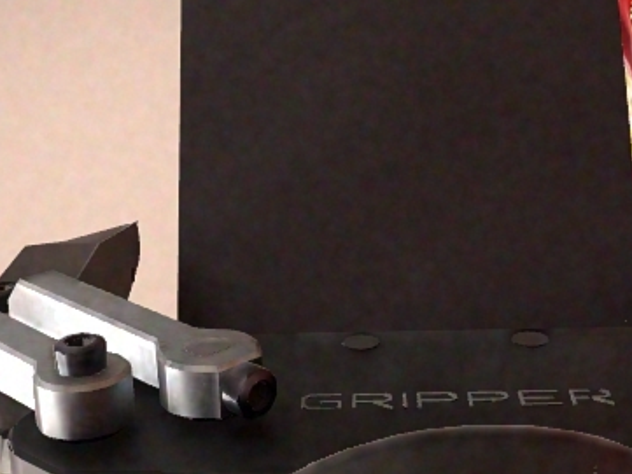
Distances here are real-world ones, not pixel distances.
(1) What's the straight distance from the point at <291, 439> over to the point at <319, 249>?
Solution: 4.1 inches.
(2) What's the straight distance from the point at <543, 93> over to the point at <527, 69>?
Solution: 0.2 inches.
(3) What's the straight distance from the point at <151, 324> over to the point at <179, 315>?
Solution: 3.5 inches.
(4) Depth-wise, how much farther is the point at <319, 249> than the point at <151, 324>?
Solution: 3.5 inches.
